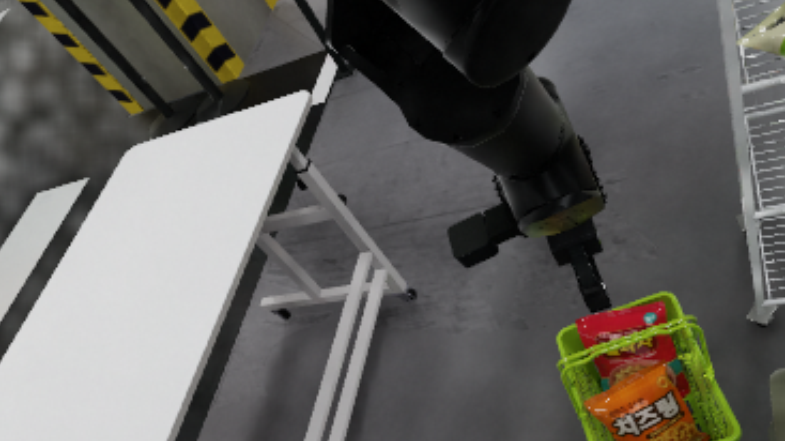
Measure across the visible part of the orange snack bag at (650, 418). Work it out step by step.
Actual span ≈ 14.6 cm
Edge pixels: (616, 439), (682, 400)
Span in pixels = √((682 − 616)² + (439 − 400)²) = 77 px
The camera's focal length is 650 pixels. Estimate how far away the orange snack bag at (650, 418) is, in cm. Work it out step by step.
Depth = focal length × actual span ÷ span in pixels = 650 × 14.6 ÷ 77 = 123.2 cm
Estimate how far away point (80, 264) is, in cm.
150.7
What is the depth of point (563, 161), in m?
0.547
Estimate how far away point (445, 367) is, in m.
1.697
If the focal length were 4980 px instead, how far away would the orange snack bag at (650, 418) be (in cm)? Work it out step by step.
Depth = focal length × actual span ÷ span in pixels = 4980 × 14.6 ÷ 77 = 944.3 cm
